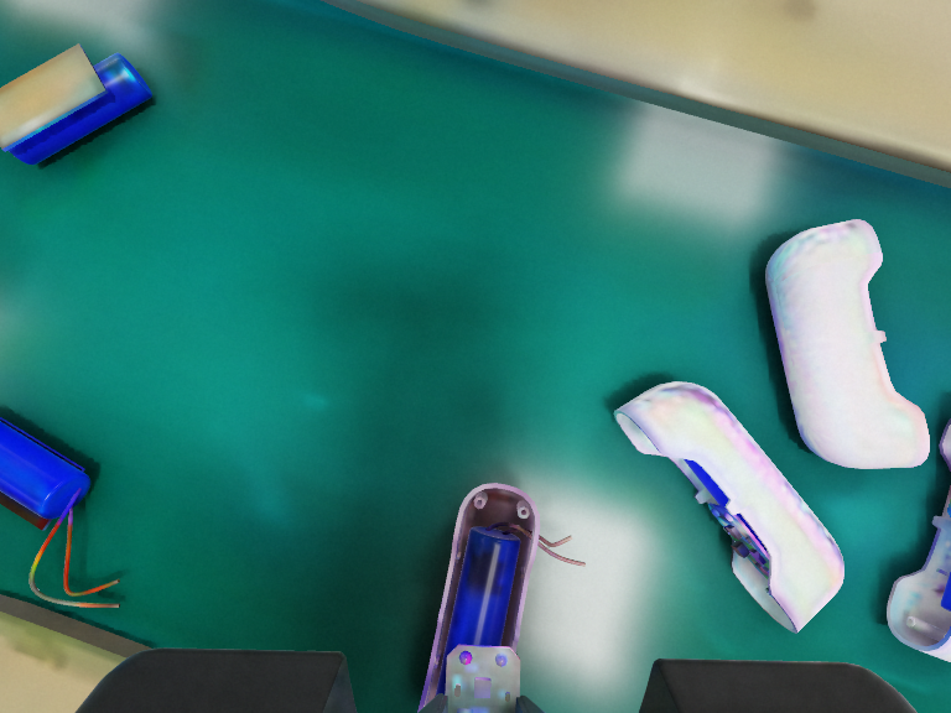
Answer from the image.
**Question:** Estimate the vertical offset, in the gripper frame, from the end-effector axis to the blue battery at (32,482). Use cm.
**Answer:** It's 3.6 cm up.

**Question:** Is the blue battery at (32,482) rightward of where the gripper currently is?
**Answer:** No

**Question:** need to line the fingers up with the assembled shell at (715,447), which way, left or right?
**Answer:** Easy: right.

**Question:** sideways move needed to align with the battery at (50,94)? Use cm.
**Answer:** 17.3 cm left to line up with the battery at (50,94).

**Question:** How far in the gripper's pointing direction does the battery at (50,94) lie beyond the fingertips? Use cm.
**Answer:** 11.8 cm forward.

